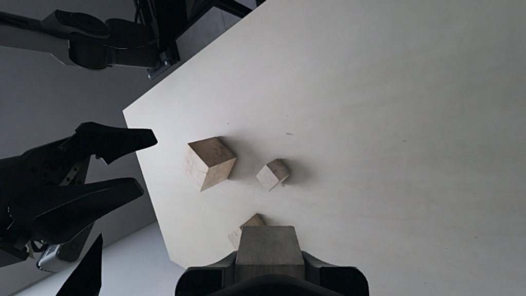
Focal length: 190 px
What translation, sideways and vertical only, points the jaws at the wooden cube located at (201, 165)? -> Slide 13.0 centimetres left and 9.5 centimetres up.
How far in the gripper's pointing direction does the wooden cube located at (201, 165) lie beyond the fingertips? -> 20.7 centimetres more.
